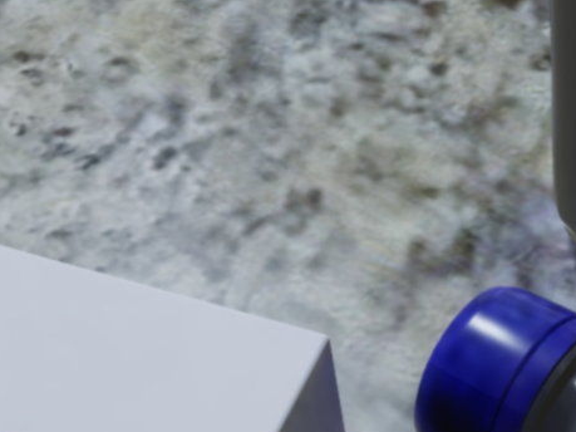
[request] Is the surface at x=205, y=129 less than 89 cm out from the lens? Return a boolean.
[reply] true
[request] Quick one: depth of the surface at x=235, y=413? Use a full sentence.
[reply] The surface at x=235, y=413 has a depth from the camera of 25.1 cm.
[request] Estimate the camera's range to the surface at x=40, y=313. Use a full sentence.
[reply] From where the picture was taken, the surface at x=40, y=313 is about 26.9 cm away.
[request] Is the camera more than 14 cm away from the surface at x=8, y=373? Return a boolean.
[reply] true
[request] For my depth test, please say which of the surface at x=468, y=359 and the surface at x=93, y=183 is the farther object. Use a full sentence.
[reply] When the surface at x=468, y=359 and the surface at x=93, y=183 are compared by camera distance, the farther is the surface at x=93, y=183.
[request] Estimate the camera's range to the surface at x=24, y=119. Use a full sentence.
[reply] In camera coordinates, the surface at x=24, y=119 has a depth of 37.0 cm.
